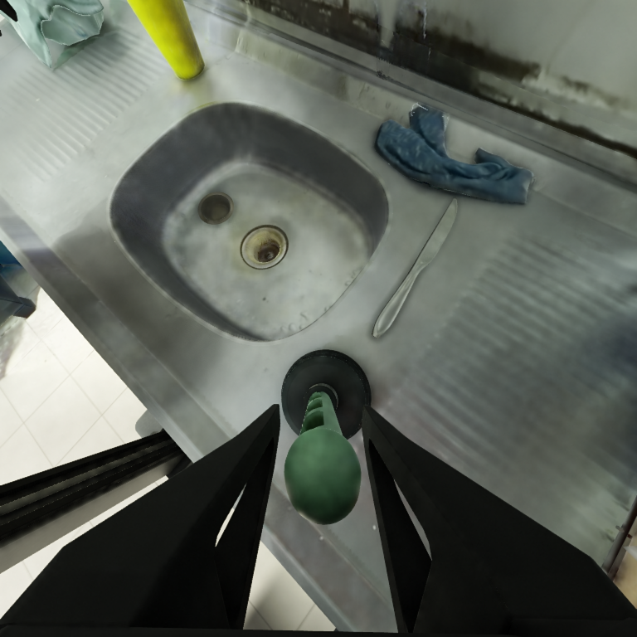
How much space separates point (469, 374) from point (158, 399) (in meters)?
0.327

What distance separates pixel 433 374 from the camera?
0.225 m

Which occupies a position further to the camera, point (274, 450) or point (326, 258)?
point (326, 258)

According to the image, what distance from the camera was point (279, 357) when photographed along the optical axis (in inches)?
9.63

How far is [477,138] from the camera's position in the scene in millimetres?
269

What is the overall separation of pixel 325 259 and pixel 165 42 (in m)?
0.399

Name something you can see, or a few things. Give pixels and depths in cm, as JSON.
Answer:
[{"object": "steel table knife", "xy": [396, 304], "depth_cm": 24.1}, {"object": "steel sink basin", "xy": [232, 276], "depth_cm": 39.4}, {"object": "drain strainer", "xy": [219, 201], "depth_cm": 42.6}, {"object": "yellow cup", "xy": [172, 21], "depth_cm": 31.0}, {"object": "blue cloth", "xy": [428, 128], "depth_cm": 27.7}]

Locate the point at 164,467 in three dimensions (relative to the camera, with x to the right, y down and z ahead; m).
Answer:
(-0.466, 0.451, 0.655)

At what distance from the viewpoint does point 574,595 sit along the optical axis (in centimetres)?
2.9

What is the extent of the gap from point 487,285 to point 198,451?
0.349 meters

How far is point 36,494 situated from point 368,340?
64.9cm

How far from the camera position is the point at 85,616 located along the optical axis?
2.7cm

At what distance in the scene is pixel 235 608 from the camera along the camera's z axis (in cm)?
6.1

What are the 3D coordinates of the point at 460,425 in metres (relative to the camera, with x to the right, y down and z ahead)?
(0.139, 0.104, 0.212)

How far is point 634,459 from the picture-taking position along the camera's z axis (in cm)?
19.2

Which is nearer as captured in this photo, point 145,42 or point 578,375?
point 578,375

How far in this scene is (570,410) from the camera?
20.5cm

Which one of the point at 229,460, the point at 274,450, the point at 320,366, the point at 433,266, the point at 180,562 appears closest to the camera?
the point at 180,562
